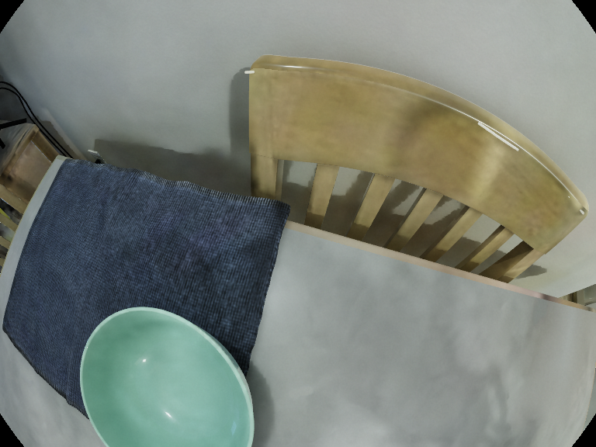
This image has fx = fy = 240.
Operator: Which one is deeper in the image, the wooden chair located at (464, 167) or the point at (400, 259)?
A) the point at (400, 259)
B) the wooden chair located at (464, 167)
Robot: A
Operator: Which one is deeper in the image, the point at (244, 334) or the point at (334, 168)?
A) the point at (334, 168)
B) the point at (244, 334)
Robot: A
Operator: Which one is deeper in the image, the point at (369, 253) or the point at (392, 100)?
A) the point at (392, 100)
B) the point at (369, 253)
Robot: B
